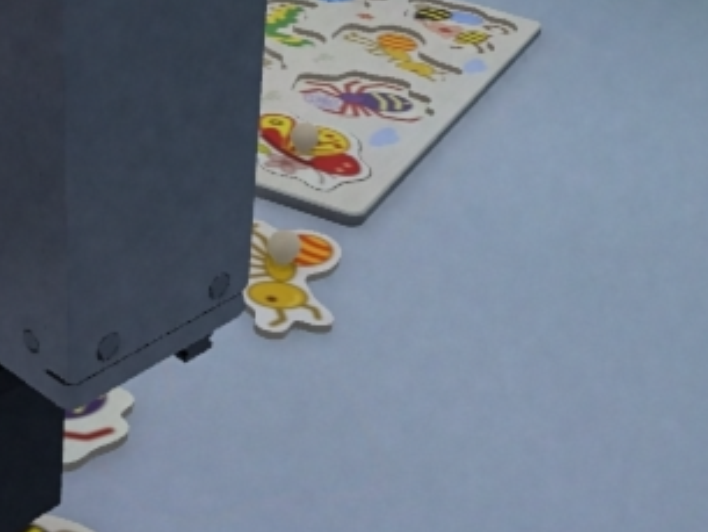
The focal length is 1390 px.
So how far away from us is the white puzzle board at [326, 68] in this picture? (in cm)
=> 68 centimetres
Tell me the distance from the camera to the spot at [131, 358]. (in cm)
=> 25 centimetres
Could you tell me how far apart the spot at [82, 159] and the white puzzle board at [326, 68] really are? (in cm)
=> 48 centimetres
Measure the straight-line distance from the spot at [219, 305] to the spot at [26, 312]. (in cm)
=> 4 centimetres
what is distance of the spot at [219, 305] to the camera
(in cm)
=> 26 centimetres
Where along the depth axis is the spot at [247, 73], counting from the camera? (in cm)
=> 24 centimetres
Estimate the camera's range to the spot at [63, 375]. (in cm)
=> 24 centimetres
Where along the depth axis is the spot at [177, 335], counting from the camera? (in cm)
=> 25 centimetres
